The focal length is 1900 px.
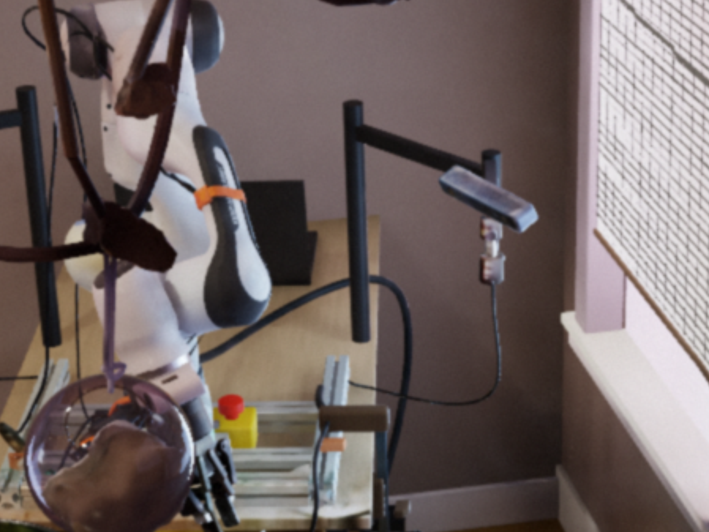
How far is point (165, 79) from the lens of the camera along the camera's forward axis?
4.128ft

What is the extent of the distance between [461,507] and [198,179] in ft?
6.194

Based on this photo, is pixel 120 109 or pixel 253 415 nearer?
pixel 120 109

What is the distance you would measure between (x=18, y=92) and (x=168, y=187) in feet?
1.926

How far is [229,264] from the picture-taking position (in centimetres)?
231.2

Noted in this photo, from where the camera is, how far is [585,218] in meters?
3.702

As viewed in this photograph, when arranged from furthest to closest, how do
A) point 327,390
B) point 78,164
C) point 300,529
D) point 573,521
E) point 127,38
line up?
1. point 573,521
2. point 327,390
3. point 300,529
4. point 127,38
5. point 78,164

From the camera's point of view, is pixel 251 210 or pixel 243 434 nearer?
pixel 243 434

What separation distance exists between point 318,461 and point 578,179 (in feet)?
3.652

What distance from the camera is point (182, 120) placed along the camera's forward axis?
2396 mm

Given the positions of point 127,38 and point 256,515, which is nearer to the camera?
point 127,38

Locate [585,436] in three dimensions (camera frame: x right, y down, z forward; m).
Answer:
(0.475, 0.352, 3.921)

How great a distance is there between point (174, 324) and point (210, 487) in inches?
8.08

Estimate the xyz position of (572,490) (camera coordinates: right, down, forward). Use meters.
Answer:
(0.461, 0.474, 4.026)

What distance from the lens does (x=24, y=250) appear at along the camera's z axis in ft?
4.263

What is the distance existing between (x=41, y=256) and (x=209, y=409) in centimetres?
152.1

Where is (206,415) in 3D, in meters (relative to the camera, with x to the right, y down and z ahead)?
(-0.182, 0.184, 2.335)

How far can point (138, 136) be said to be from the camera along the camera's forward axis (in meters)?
2.403

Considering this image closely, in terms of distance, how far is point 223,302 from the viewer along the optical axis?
230.6cm

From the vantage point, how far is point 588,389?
3.860 m

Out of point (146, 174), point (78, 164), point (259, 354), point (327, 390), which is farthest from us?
point (259, 354)

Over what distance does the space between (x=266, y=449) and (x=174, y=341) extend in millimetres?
599

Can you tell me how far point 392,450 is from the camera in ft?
11.925
